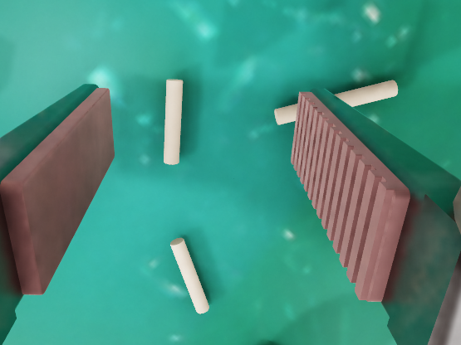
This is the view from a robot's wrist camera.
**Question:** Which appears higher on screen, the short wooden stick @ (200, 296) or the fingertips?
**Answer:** The fingertips

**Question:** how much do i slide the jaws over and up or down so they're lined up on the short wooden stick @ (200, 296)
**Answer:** Left by 0.1cm, down by 6.9cm

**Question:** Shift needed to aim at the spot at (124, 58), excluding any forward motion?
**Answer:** Left by 2.5cm, up by 1.3cm

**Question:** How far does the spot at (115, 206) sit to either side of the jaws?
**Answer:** Left by 3.1cm

